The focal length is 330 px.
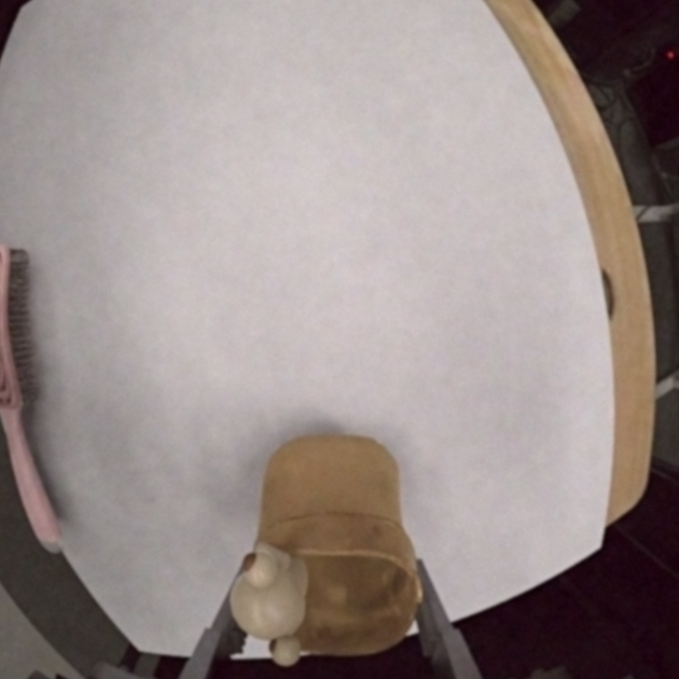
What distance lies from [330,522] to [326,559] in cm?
8.0

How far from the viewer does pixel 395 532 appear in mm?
99

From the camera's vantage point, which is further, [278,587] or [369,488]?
[369,488]

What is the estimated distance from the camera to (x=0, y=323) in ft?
0.424

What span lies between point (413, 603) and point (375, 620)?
0.038 meters

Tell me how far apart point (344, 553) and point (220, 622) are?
51 mm

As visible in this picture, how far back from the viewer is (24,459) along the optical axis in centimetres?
15.0

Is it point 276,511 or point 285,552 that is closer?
point 285,552

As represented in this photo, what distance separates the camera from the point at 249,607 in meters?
0.065

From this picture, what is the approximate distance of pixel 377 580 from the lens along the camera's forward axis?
0.135 meters

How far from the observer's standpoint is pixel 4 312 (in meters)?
0.131

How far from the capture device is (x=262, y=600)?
0.218ft

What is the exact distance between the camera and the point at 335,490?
11.6 centimetres

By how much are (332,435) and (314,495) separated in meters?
0.042

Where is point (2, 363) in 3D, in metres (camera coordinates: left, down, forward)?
(0.221, 0.016, 0.140)

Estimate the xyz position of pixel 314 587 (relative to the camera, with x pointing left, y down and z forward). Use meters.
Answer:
(0.012, 0.123, 0.134)
